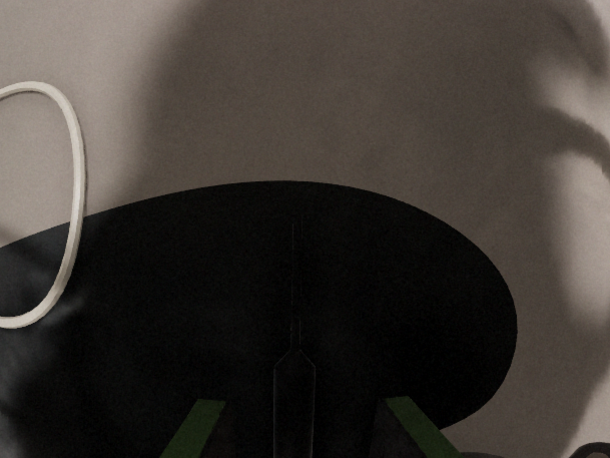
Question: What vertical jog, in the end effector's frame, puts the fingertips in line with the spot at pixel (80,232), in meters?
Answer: The up/down offset of the spot at pixel (80,232) from the tool axis, in the gripper's frame, is 0.056 meters up.

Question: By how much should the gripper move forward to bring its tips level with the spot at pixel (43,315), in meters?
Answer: 0.005 meters.

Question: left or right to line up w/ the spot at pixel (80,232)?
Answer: Easy: left.

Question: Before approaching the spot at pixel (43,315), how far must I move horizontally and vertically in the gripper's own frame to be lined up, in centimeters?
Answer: The gripper should go 8.7 centimeters left and 2.8 centimeters up.

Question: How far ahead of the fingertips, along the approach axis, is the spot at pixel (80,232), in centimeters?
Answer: 0.6 centimeters from the fingertips.

